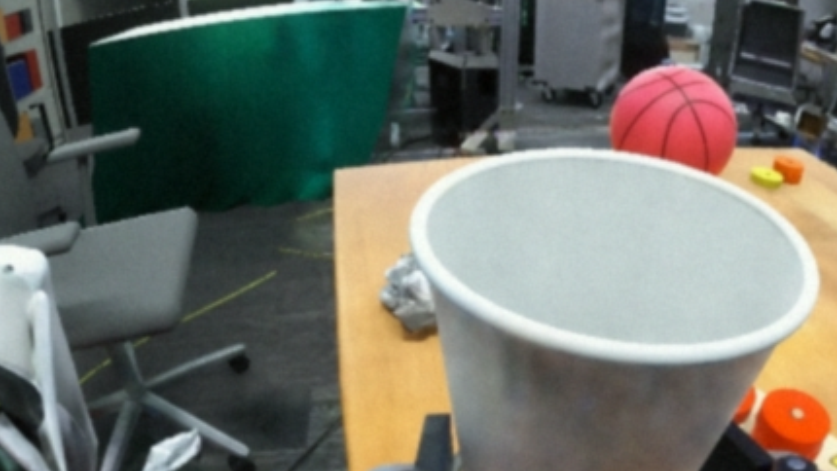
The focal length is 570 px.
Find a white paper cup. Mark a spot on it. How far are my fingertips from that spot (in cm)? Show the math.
Where the fingertips would meet: at (571, 428), depth ≈ 16.9 cm
White paper cup: at (612, 316), depth ≈ 17.6 cm
Forward = object depth - fingertip depth = 17.6 - 16.9 = 0.7 cm
Right of the fingertips ≈ 1.3 cm
Down from the fingertips ≈ -3.4 cm
Total distance = sqrt(forward^2 + right^2 + down^2) = sqrt(0.7^2 + 1.3^2 + (-3.4)^2) = 3.7 cm
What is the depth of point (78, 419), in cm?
33.3
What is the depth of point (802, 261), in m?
0.11
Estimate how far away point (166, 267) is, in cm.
102.9
